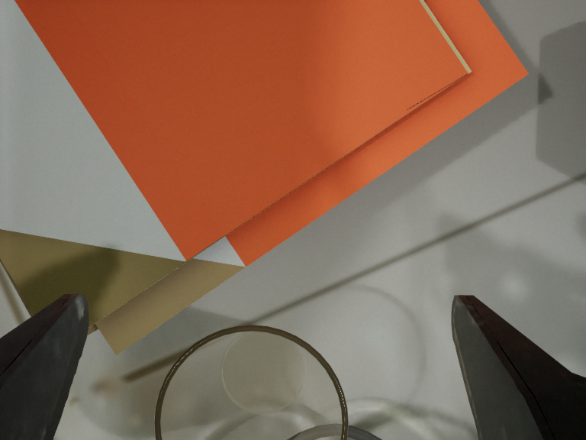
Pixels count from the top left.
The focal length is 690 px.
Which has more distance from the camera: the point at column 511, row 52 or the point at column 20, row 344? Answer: point at column 511, row 52
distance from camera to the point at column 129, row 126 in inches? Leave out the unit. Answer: 9.9
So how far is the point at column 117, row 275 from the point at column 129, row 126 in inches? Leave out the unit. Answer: 2.1
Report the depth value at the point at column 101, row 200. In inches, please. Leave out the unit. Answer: 9.9
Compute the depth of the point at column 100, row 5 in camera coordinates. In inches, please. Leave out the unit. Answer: 9.9
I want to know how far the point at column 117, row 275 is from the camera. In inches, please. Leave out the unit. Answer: 9.9
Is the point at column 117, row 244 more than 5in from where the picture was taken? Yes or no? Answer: Yes
